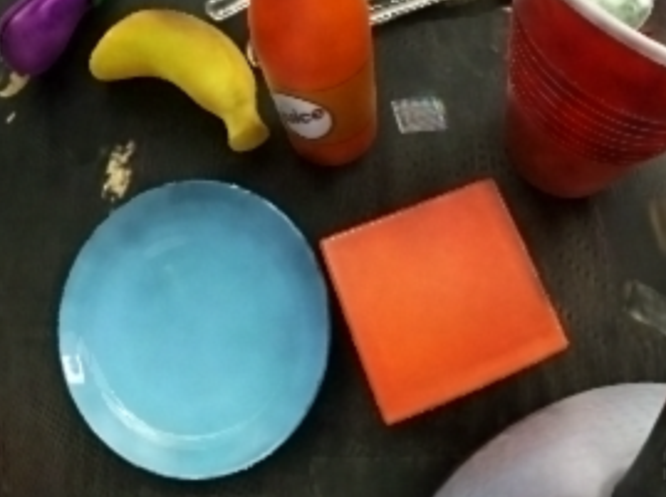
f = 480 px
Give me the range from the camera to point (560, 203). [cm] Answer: Roughly 16.0 cm.
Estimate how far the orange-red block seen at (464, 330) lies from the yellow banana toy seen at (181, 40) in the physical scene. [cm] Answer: 14.2 cm
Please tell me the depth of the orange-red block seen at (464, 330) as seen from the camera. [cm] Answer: Around 10.8 cm.
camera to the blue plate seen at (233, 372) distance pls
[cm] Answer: The depth is 15.1 cm.
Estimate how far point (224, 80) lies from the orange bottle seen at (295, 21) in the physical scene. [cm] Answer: Roughly 6.8 cm in a straight line.
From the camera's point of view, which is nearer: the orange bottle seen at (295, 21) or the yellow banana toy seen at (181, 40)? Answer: The orange bottle is nearer the lens.
